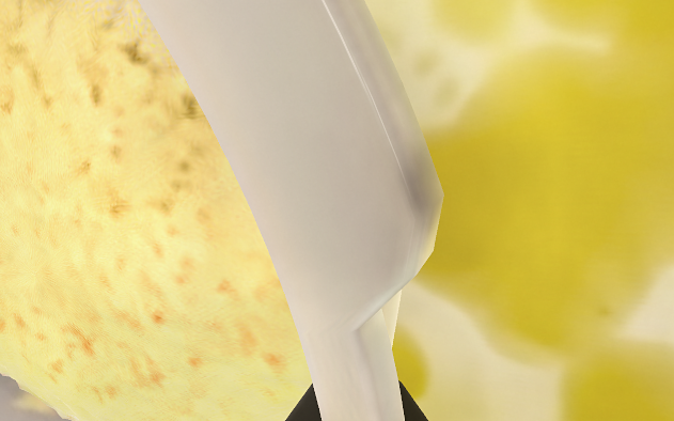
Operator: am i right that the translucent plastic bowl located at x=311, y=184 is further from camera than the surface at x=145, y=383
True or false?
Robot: False.
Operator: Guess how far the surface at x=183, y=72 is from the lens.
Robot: 6.1 cm.
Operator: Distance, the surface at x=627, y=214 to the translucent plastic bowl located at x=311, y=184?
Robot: 15.1 cm.
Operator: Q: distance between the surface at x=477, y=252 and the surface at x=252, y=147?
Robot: 15.9 cm.
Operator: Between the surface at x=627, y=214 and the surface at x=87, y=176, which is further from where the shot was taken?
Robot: The surface at x=627, y=214.
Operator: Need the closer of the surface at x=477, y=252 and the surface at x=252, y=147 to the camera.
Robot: The surface at x=252, y=147.
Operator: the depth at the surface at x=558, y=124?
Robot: 17.9 cm.
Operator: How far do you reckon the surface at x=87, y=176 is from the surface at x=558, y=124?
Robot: 14.3 cm.
